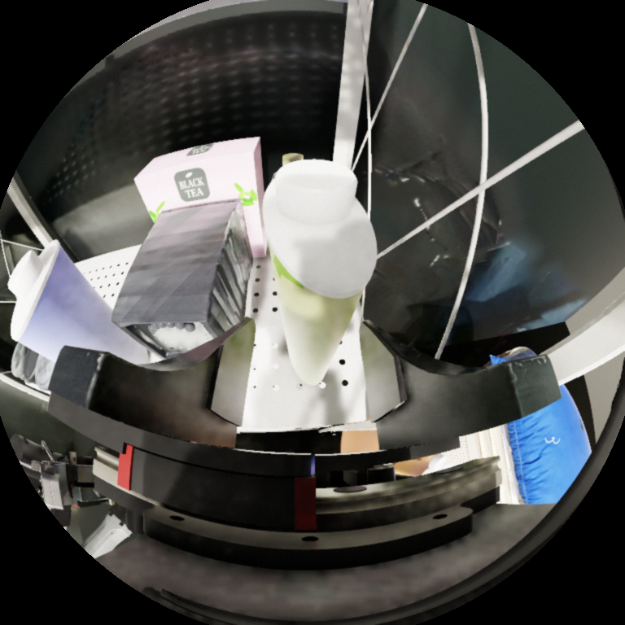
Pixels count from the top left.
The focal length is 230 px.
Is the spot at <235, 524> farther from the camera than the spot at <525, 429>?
No
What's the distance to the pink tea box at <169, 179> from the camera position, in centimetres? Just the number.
20.1
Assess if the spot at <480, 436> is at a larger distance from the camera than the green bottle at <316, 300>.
Yes
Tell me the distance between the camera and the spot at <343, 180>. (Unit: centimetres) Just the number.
8.5
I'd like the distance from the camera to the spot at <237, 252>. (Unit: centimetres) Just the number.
25.5
